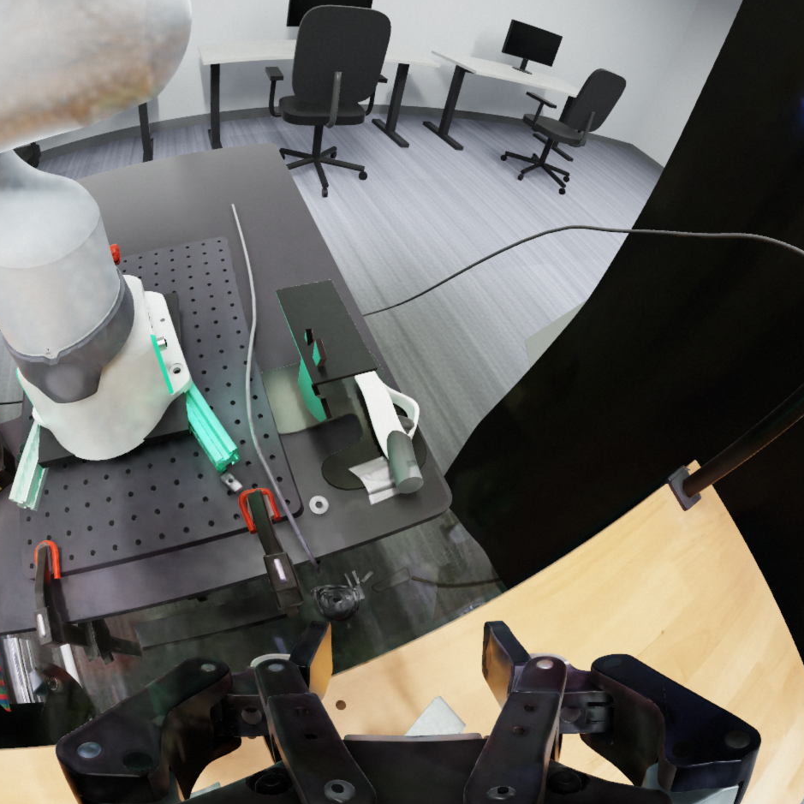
How far in front of the tool tip does the cylinder sit along the gripper's axis, ignoring sideways offset? Use centimetres. Use a full sentence. -> The remaining forward travel before the fingers are even with the cylinder is 26.9 centimetres.
What's the along-axis gap between the gripper tips and the surface at <613, 555>? Use centimetres. Use a full sentence. -> Moving straight along its axis, the tool tip reaches the level of the surface at <613, 555> after 27.8 centimetres.
gap between jaw tips and the surface at <61, 205>? Use centimetres. Use a full sentence. -> The distance from the fingertips to the surface at <61, 205> is 31.2 centimetres.
Sighting down the gripper, is the cylinder within 3.9 centimetres of that line? (yes/no) -> No
The distance from the gripper fingertips to the surface at <147, 509> is what? Use centimetres. Use a full sentence. -> The surface at <147, 509> lies roughly 32.0 centimetres from the fingertips.
Please report the left/right offset of the surface at <613, 555> from the gripper. Use centimetres. Use a full sentence. -> The TCP must translate sideways to align with the surface at <613, 555>, by 23.5 centimetres right.
